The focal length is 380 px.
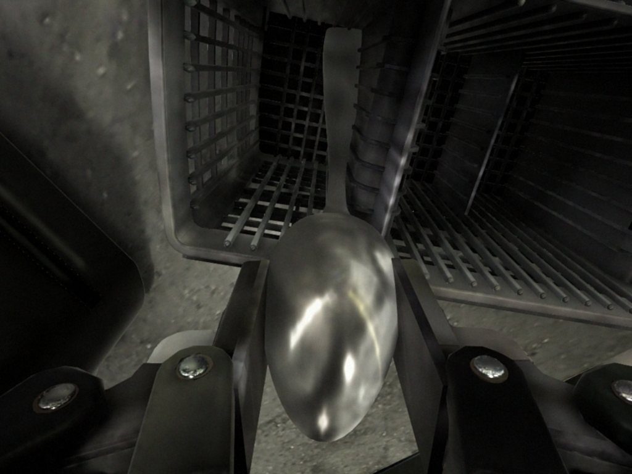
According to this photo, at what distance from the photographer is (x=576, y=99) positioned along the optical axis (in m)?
0.17

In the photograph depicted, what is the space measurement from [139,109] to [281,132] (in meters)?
0.08

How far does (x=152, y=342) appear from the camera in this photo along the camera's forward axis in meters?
0.26

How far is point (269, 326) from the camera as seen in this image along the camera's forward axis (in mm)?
89

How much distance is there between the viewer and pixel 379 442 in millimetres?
302

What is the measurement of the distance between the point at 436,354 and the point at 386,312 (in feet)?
0.08

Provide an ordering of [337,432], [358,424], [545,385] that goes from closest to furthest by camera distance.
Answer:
1. [545,385]
2. [337,432]
3. [358,424]

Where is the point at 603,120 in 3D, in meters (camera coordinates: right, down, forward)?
(0.116, -0.047, 0.152)

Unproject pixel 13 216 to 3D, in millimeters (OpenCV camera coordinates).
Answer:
(-135, -9, 168)

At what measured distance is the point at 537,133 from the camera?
0.19 meters

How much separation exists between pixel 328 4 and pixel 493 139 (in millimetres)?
83

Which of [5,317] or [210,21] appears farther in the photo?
[5,317]

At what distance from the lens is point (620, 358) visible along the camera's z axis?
0.35 meters

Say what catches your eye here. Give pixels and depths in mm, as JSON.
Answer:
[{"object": "spoon", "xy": [318, 302], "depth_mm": 84}, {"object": "dark grey cutlery basket", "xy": [593, 126], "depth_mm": 157}]

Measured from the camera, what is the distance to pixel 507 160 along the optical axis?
207 mm

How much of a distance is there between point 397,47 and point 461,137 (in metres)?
0.09

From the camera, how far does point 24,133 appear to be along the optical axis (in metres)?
0.20

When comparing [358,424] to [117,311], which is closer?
[117,311]
